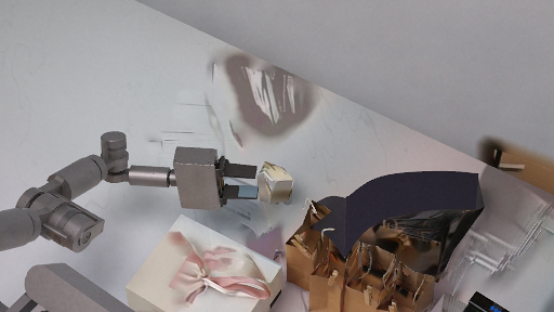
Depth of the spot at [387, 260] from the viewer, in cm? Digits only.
187
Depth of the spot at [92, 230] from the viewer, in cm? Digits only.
163
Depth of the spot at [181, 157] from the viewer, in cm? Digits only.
180
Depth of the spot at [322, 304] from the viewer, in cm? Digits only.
191
